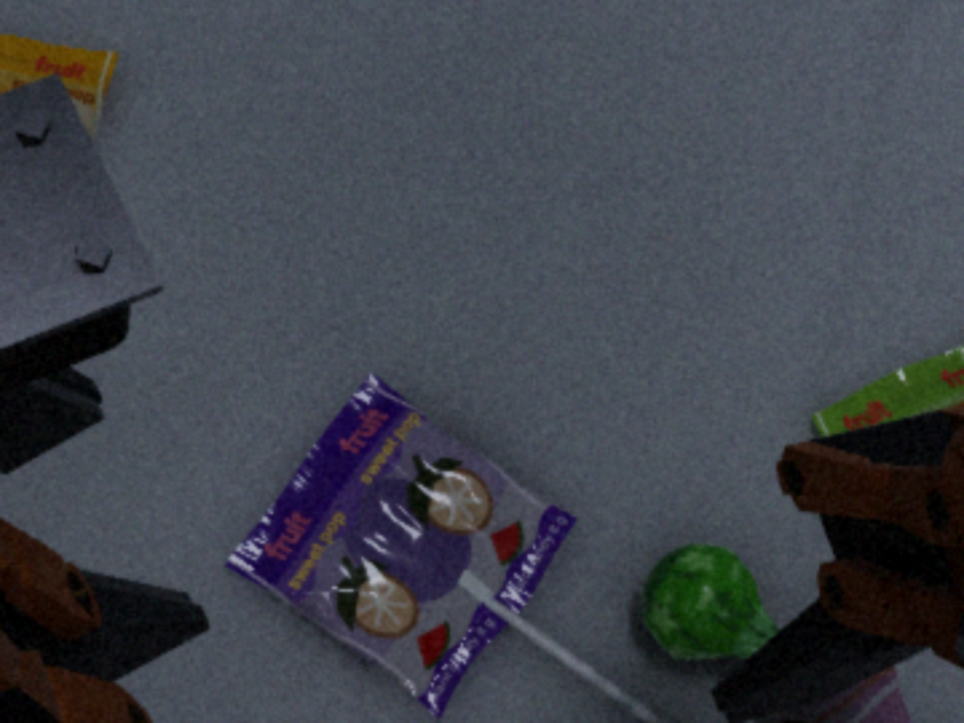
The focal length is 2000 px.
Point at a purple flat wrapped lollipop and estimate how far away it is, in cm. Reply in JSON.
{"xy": [416, 574], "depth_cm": 45.5}
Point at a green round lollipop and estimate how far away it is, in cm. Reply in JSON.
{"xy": [713, 606], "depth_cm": 43.8}
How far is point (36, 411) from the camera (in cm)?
31.9
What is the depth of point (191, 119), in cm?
49.5
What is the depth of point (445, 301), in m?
0.48
